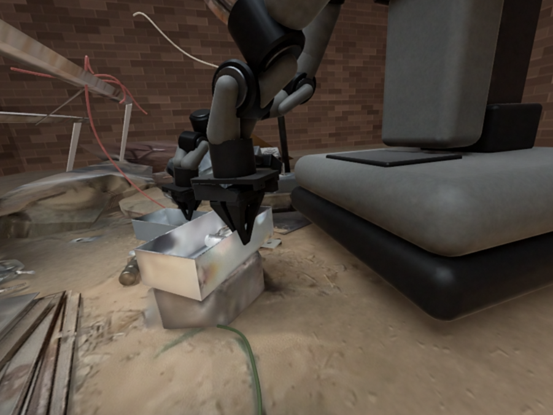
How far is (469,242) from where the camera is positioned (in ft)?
0.74

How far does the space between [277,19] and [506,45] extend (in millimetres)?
458

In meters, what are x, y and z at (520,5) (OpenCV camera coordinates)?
(0.418, -0.345, 0.380)

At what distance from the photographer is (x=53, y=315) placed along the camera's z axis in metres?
0.33

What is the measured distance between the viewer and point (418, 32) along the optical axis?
0.39m

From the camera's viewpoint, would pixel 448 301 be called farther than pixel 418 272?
No

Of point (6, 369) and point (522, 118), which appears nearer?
point (6, 369)

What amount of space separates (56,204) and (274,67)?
82.7 centimetres

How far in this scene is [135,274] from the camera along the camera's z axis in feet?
1.46

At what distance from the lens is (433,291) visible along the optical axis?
239 mm

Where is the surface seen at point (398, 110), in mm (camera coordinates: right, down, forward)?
(243, -193, 455)

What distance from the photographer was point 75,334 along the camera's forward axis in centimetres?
32.9

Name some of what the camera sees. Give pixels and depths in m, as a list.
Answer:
- red cord (87,96): 0.575 m
- silver metal box (205,248): 0.396 m

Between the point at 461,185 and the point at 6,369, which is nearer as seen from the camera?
the point at 461,185

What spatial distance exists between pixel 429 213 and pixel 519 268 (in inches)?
4.88

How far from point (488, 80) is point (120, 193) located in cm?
100.3

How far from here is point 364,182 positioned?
1.124 ft

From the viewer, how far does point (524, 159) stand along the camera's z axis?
0.33m
